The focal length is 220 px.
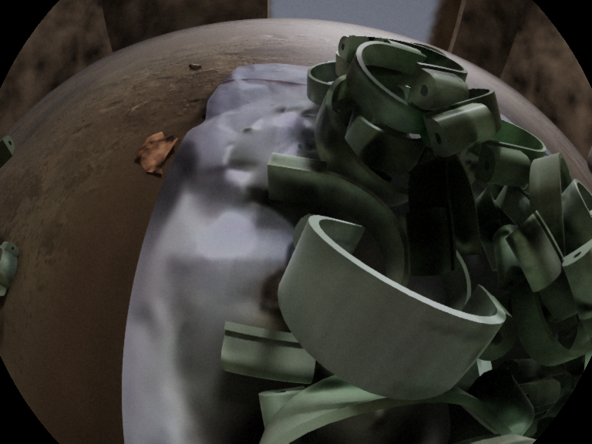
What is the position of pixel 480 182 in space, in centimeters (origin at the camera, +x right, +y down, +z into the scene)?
(16.9, -3.6, 15.4)

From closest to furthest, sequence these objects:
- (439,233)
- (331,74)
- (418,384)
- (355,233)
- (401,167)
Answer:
(418,384)
(439,233)
(355,233)
(401,167)
(331,74)

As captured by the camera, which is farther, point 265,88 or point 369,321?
point 265,88

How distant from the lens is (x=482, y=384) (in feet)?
0.14

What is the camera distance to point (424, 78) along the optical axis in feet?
0.25

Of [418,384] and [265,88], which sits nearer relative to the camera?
[418,384]

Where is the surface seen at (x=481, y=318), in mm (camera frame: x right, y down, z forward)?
(35, 18, 29)

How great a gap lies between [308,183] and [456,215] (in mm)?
90

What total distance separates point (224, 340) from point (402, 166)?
0.13m

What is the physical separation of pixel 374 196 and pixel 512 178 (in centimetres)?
9.0

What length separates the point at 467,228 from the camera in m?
0.10

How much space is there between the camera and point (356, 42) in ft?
0.39

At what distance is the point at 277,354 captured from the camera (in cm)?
6.6

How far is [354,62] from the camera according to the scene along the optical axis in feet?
0.32

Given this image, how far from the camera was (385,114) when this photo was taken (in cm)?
10.1

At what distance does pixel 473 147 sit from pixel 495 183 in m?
0.04

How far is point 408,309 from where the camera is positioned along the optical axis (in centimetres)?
3.1
